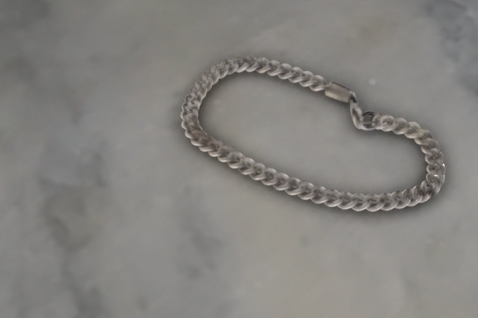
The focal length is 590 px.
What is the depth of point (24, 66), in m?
0.19
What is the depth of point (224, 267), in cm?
16.2
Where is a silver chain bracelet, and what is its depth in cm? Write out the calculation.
Location: (340, 91)
Edges: (190, 89), (439, 189)
Size in pixels = sqrt((439 - 190)**2 + (189 - 89)**2) = 268 px
Physical size ~ 8.2 cm
Distance from the camera = focal length * physical size / size in pixels = 590 * 8.2 / 268 = 18.1 cm
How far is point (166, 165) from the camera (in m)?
0.18
